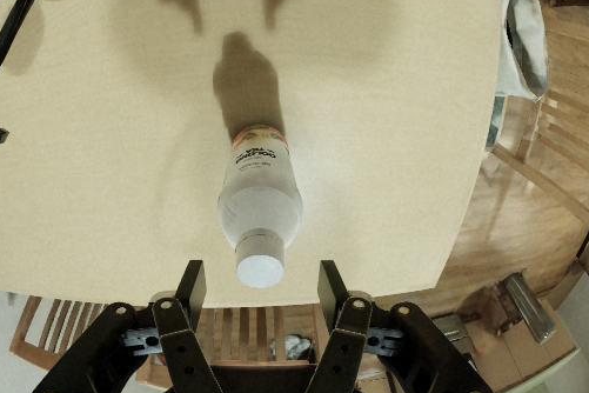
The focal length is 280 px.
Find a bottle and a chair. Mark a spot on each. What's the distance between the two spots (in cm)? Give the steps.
Bottle: pixel (245, 199), depth ≈ 18.9 cm
Chair: pixel (38, 357), depth ≈ 59.6 cm
Gap across the image ≈ 81.0 cm
Depth gap = 59.6 - 18.9 = 40.7 cm
Total distance = √(gap across the image² + depth gap²) = √(81.0² + 40.7²) = 90.7 cm
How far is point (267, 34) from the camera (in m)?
0.26
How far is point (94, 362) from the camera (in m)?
0.07
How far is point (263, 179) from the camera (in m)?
0.20
